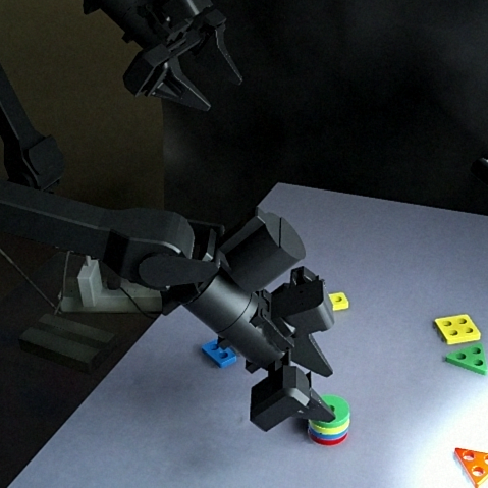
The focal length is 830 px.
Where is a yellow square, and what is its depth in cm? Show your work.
Location: (462, 329)
Endpoints: (439, 332), (475, 326)
Size in the image = sqrt((475 - 439)^2 + (332 - 326)^2) = 36 px
Real size ≈ 4.7 cm
Depth = focal length * real size / size in the image = 830 * 4.7 / 36 = 108.4 cm
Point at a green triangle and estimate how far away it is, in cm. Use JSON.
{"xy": [477, 347], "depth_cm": 102.5}
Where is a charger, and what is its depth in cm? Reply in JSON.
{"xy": [86, 281], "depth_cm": 130.4}
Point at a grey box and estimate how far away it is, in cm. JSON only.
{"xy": [59, 348], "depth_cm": 125.1}
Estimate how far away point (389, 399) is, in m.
0.967
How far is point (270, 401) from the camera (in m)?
0.793
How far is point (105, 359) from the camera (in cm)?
126.0
